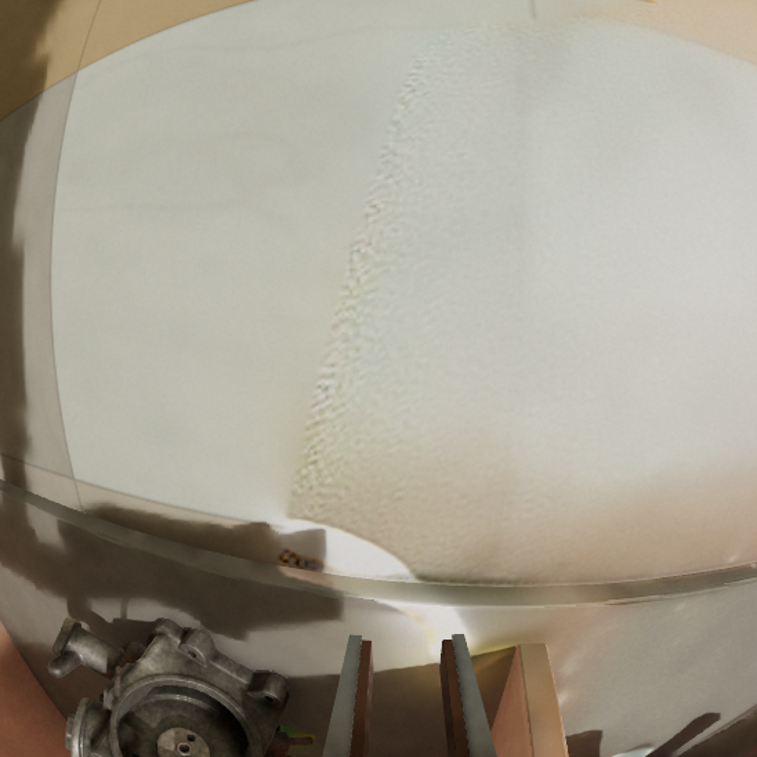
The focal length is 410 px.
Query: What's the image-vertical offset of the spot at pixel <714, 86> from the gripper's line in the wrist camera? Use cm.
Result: Looks like 23.3 centimeters up.
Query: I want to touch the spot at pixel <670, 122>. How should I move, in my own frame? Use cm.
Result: 13.3 centimeters to the right, 20.1 centimeters up and 7.7 centimeters forward, relative to the hand.
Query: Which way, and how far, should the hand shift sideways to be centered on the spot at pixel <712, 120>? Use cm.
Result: Estimate: 16.1 centimeters to the right.
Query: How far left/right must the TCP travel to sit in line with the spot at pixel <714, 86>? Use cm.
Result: 16.8 centimeters to the right, roughly.
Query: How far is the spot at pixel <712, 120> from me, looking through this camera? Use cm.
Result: Depth: 14.2 centimeters.
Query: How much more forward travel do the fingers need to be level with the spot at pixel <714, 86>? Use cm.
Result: I'd say 7.2 centimeters.
